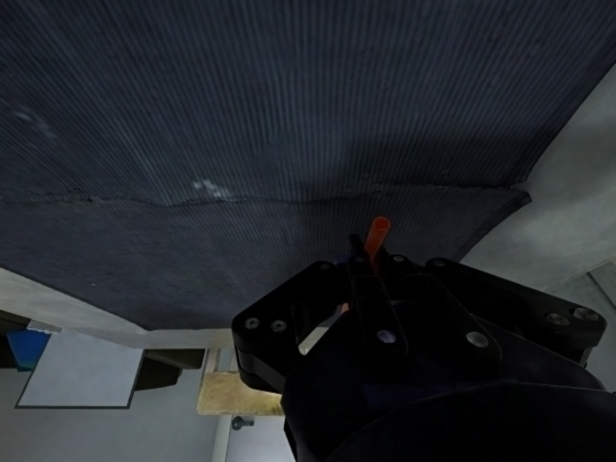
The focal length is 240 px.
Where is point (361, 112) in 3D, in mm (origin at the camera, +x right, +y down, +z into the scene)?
(25, -55, 111)

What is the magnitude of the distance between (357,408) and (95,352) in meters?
1.846

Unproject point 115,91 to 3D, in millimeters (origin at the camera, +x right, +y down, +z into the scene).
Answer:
(-83, -60, 105)

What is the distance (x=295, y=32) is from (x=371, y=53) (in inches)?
1.16

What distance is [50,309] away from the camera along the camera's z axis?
35.5cm

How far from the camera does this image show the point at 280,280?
0.263m

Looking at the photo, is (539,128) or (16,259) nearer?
(539,128)

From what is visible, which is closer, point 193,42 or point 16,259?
point 193,42

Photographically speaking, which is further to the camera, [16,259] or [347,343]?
[16,259]

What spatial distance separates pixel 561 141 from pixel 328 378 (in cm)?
16.5

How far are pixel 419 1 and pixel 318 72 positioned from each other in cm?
3.9

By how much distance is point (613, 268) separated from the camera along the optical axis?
120.8cm

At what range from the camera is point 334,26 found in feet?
0.283

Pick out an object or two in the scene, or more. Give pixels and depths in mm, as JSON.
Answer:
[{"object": "straw", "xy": [379, 230], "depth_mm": 117}]

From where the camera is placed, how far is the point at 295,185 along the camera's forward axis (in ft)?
0.470

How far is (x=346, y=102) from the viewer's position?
10.8cm

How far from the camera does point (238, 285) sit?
274mm

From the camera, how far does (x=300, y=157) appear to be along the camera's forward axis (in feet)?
0.426
